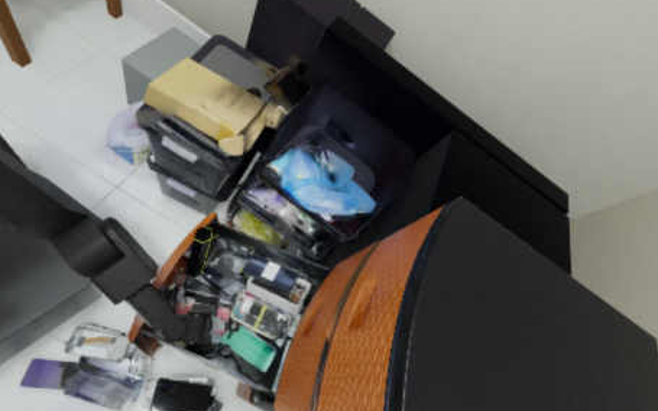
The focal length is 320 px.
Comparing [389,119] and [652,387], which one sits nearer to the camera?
[652,387]

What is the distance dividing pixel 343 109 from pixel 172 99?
493mm

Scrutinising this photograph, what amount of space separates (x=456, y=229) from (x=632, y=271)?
3.365 feet

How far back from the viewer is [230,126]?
2.838ft

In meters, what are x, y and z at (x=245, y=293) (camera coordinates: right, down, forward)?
(-0.272, 0.283, 1.043)

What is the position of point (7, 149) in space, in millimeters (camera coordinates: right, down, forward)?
(-950, -165, 931)

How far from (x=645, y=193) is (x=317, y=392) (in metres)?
1.435

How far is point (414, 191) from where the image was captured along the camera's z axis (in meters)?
0.909

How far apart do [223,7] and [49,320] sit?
130.6cm

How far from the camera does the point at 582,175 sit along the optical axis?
1.286m

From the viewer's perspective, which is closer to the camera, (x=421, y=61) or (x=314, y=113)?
(x=314, y=113)

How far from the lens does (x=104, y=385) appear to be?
0.968m

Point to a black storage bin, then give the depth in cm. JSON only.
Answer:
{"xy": [168, 129], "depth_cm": 85.5}

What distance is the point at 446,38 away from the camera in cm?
110.7

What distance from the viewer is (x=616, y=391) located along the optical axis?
548 millimetres

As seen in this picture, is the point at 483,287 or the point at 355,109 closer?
the point at 483,287

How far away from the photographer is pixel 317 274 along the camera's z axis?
3.380 feet

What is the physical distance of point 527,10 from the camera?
0.963 metres
